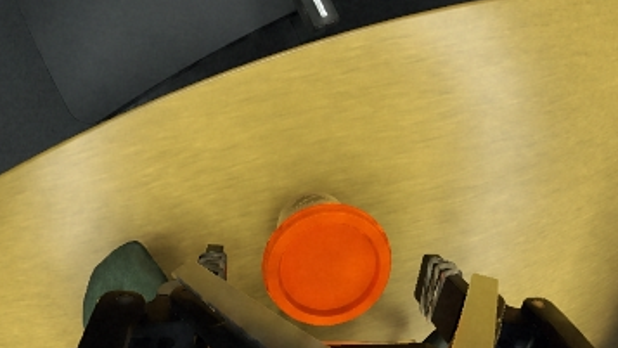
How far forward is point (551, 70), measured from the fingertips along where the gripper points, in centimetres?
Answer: 3.0 centimetres
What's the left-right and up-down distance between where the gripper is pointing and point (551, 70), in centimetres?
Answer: 14.3 centimetres right, then 9.7 centimetres up
